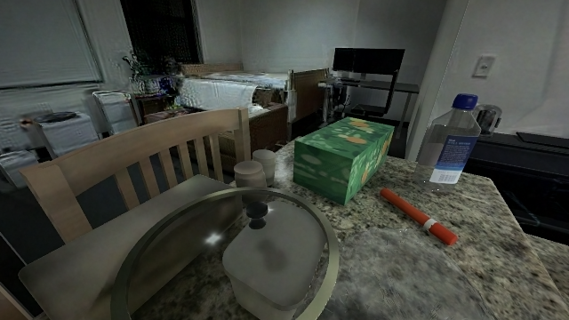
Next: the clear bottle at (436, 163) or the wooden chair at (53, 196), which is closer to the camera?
the wooden chair
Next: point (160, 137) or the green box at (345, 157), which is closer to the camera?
the green box at (345, 157)
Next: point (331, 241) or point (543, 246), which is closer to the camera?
point (331, 241)
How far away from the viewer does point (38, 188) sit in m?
0.289 m
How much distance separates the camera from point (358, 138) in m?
0.405 m
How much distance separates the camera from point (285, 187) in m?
0.417 m
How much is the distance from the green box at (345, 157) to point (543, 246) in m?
0.502 m
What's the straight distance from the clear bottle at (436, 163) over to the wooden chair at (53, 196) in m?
0.622 m
